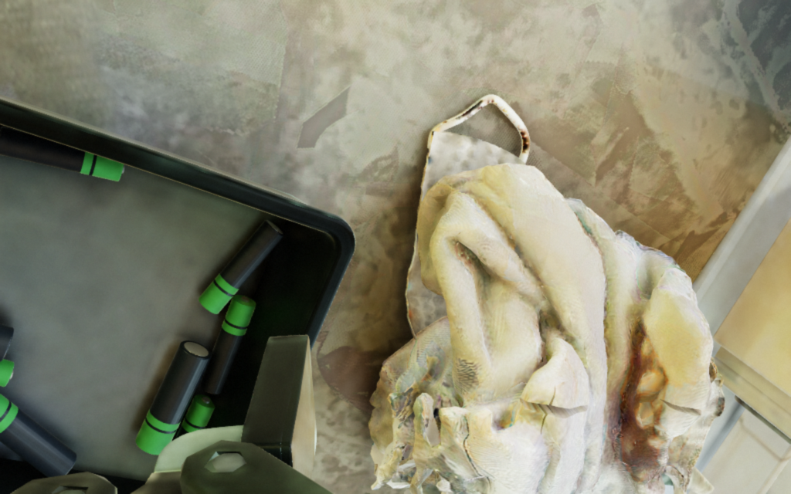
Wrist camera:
The crumpled off-white cloth at column 579, row 307: left or right of the hand? Answer in a sentence. -> To reach the crumpled off-white cloth at column 579, row 307, the hand has to go right.
How far does the battery at column 215, row 366 sit from the gripper fingertips? Answer in a sentence. -> The separation between the fingertips and the battery at column 215, row 366 measures 23.5cm.
What's the approach distance from the fingertips to the crumpled off-white cloth at column 579, row 307? Answer in a sentence. -> Along the tool axis, the crumpled off-white cloth at column 579, row 307 sits beyond the tool tip by 17.3cm.
How far left or right of the fingertips is the point at column 412, row 245? Answer in a sentence. -> The side-to-side move that centers the gripper on the point at column 412, row 245 is 1.4cm to the left.
